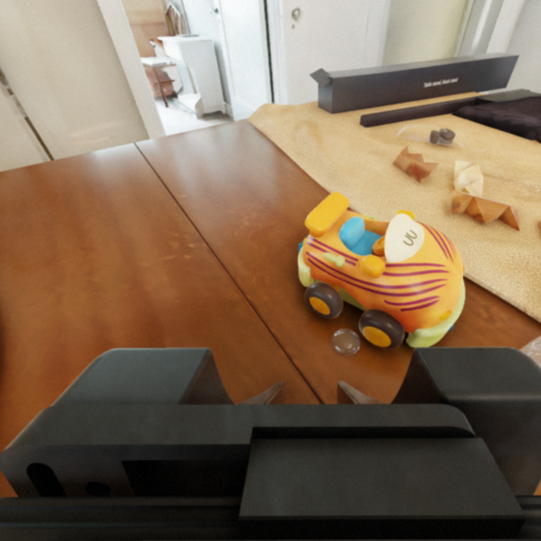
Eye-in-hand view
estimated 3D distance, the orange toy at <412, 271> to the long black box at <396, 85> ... 21.9 inches
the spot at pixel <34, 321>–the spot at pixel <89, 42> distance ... 64.5 inches
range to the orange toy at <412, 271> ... 6.0 inches
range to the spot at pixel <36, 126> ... 55.3 inches
